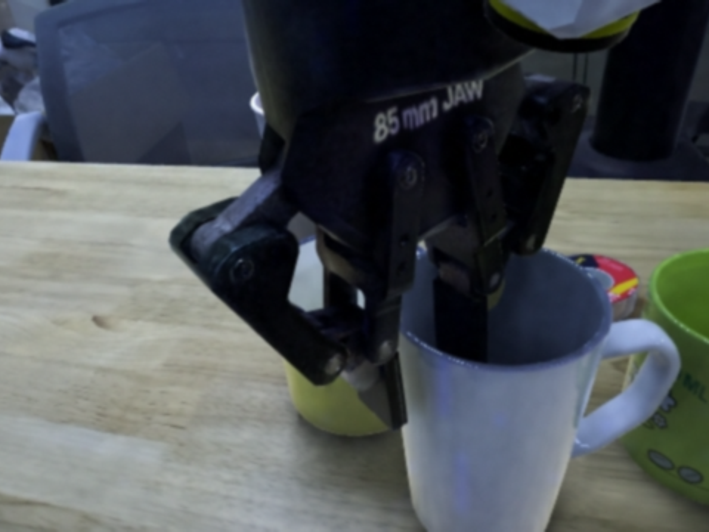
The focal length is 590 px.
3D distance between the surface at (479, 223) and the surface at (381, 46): 7.4 centimetres
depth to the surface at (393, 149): 15.1 centimetres
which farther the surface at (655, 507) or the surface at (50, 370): the surface at (50, 370)
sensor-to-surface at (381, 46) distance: 11.7 centimetres
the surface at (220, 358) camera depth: 40.1 centimetres
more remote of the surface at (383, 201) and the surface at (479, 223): the surface at (479, 223)
